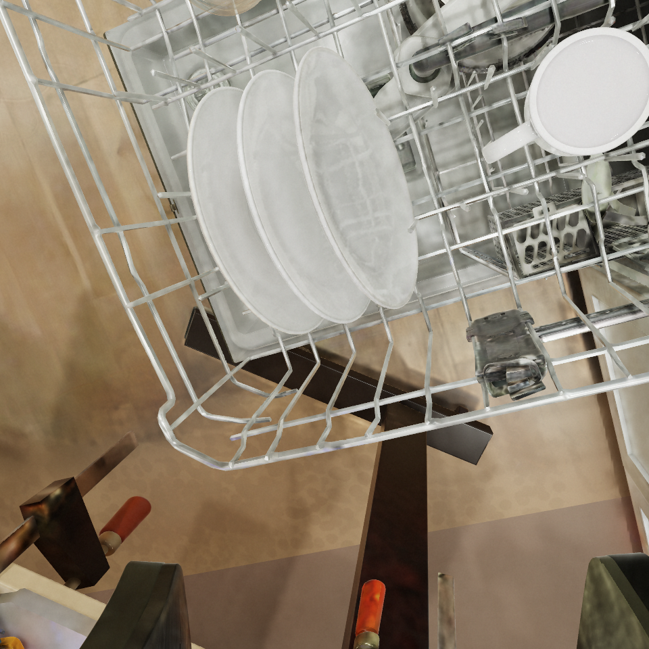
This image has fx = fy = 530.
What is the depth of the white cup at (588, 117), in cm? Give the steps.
Physical span ≈ 7.7 cm
Edges: (532, 79), (624, 141)
Span in pixels = √((624 − 532)² + (141 − 79)²) = 111 px
Depth = focal length × physical span / span in pixels = 530 × 7.7 / 111 = 36.8 cm
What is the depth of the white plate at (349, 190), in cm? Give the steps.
Physical span ≈ 19.7 cm
Edges: (314, 47), (395, 308)
Span in pixels = √((395 − 314)² + (308 − 47)²) = 273 px
Depth = focal length × physical span / span in pixels = 530 × 19.7 / 273 = 38.2 cm
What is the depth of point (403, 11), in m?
0.755
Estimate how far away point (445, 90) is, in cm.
48.8
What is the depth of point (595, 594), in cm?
7.4
